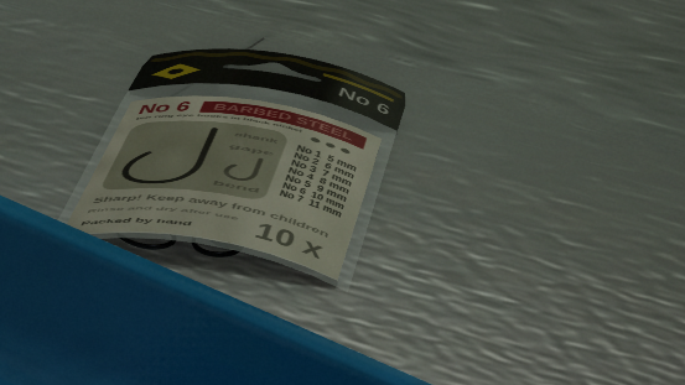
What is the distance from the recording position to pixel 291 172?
2.190 ft

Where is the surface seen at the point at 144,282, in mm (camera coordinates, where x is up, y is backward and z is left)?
(-18, -564, 39)

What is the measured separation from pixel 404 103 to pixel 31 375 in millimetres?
181

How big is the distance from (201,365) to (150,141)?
0.435ft

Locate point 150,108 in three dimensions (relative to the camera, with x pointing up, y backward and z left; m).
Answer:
(0.021, -0.698, 0.047)

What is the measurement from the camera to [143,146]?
2.218ft

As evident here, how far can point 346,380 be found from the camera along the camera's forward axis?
0.54m

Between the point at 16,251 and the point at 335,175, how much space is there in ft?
0.38

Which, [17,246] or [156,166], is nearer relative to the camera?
[17,246]

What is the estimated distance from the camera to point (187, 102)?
0.70 meters

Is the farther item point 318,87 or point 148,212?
point 318,87

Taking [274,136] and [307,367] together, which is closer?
[307,367]

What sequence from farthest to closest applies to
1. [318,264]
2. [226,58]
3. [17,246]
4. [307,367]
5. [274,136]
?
1. [226,58]
2. [274,136]
3. [318,264]
4. [17,246]
5. [307,367]

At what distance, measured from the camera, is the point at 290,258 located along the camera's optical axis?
631mm

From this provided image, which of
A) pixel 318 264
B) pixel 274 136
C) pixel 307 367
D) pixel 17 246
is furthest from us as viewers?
pixel 274 136

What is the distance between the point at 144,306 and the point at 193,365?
0.02 metres

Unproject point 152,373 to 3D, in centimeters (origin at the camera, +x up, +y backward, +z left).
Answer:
(-3.6, -56.1, 3.7)

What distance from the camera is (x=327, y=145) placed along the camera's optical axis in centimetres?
68.6

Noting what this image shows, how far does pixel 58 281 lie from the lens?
57.4 centimetres

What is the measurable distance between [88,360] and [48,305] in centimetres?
1.5

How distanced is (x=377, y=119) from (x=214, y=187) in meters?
0.07

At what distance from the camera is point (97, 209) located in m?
0.65

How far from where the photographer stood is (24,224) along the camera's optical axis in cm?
58.0
